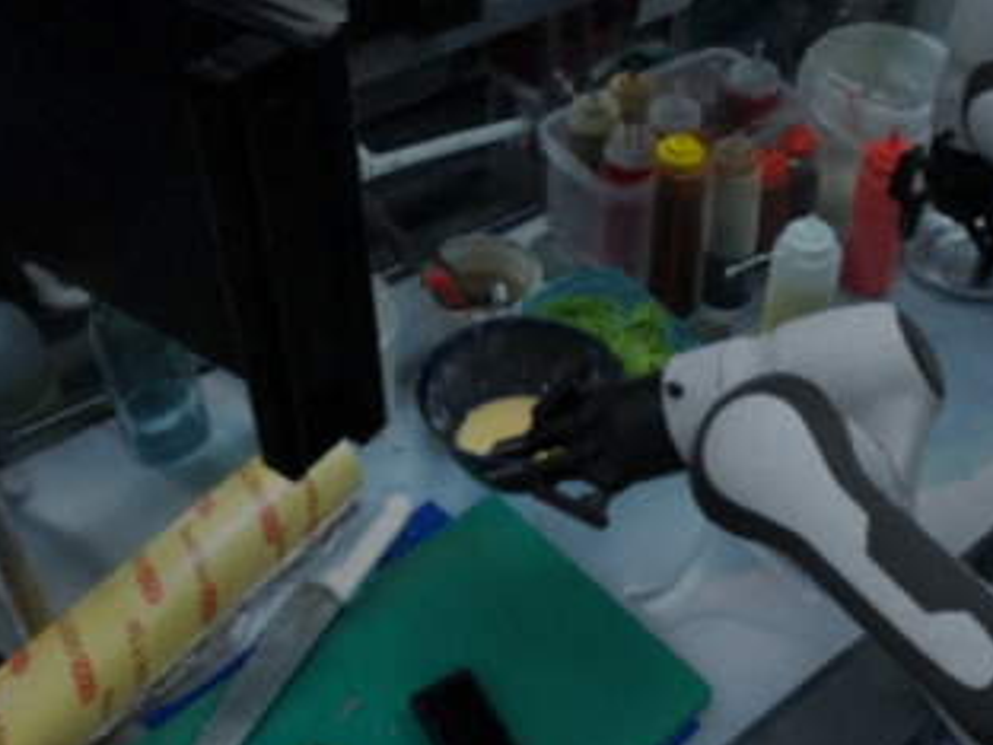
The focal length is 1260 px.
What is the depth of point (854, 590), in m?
0.670
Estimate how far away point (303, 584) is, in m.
1.269
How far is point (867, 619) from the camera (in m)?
0.664
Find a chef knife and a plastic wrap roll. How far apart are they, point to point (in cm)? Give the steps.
Chef knife: at (237, 708), depth: about 116.4 cm
Plastic wrap roll: at (227, 590), depth: about 121.4 cm
Offset in the image plane: about 9.8 cm
Depth offset = 121.4 - 116.4 = 5.0 cm
Total distance = sqrt(offset in the image plane^2 + depth offset^2) = sqrt(9.8^2 + 5.0^2) = 11.0 cm
